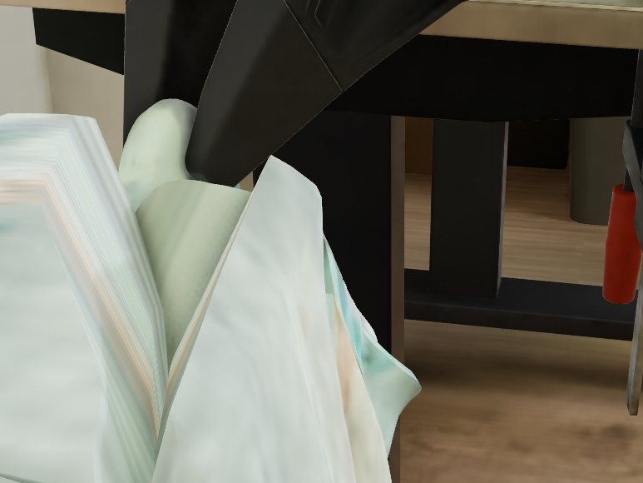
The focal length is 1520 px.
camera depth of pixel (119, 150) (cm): 156.0
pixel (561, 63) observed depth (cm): 83.1
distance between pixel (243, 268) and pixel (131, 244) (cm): 4.3
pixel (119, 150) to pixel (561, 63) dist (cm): 80.3
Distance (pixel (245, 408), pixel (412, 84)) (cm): 68.4
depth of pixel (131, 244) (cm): 22.8
